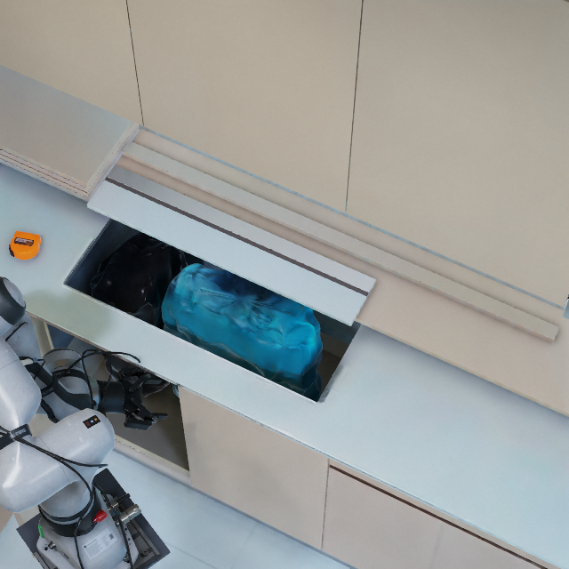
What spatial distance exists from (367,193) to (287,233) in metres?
0.716

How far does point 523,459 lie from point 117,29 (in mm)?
1285

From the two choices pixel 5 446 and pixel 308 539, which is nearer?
pixel 5 446

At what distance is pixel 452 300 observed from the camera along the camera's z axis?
316.5 centimetres

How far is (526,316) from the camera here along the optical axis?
312.7 cm

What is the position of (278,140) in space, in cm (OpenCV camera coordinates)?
(-1.1, -27.4, 256.2)

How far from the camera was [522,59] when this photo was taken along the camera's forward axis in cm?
206.6

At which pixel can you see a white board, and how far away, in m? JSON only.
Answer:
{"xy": [122, 196], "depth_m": 3.293}

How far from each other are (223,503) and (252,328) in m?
0.775

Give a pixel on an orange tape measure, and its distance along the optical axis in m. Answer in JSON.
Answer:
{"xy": [27, 243], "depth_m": 3.219}

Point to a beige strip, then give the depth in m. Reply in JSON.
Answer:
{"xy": [484, 300], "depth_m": 3.147}

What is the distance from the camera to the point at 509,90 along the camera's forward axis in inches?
84.11

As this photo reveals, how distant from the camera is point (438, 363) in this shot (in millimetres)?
3099

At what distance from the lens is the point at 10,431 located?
98.22 inches

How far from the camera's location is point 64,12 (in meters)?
2.569

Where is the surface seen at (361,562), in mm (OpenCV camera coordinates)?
(204, 736, 3577)

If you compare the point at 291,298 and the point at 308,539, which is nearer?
the point at 291,298

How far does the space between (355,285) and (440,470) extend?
1.597ft

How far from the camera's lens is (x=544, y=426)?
3020mm
